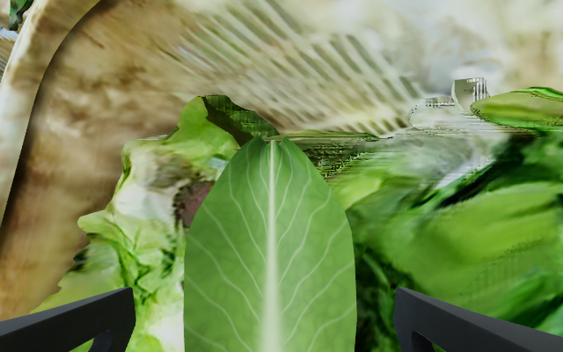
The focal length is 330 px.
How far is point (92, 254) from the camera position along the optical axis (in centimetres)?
21.4

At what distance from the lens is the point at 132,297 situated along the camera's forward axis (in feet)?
0.360

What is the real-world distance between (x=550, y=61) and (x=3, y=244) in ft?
1.083

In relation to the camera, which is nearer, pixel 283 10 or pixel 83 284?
pixel 283 10

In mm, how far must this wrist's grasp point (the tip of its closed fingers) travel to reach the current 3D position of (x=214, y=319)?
50

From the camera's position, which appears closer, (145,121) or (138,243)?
(138,243)

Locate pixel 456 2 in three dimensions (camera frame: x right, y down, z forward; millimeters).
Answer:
(77, -77, 145)

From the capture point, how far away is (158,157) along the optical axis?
0.753ft

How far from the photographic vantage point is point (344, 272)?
148 millimetres

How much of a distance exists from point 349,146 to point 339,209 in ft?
0.421

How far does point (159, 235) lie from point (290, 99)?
142 mm

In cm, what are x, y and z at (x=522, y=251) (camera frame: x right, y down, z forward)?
(12.2, 3.8, 16.6)

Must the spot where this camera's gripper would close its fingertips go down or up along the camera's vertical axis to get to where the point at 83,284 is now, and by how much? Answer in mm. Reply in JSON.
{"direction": "down", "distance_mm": 26}

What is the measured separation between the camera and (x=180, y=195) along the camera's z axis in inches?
9.40

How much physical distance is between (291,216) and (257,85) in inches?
4.72

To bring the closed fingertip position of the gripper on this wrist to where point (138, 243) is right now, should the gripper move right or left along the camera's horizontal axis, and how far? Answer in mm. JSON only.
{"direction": "left", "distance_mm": 91}

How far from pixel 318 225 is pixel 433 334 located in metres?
0.081

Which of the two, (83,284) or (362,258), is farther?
(83,284)

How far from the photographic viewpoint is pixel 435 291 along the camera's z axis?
0.127 meters

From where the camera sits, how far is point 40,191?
211 millimetres

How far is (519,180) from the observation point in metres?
0.174

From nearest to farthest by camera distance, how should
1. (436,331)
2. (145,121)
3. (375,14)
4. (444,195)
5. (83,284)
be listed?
(436,331)
(375,14)
(444,195)
(83,284)
(145,121)

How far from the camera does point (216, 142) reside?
9.92 inches

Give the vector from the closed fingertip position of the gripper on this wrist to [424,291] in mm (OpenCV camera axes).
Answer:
(62, 2, 18)

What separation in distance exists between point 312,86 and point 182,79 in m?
0.096

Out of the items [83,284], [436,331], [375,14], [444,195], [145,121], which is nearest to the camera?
[436,331]

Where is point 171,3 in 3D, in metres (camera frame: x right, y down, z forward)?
(-0.059, -0.092, 0.174)
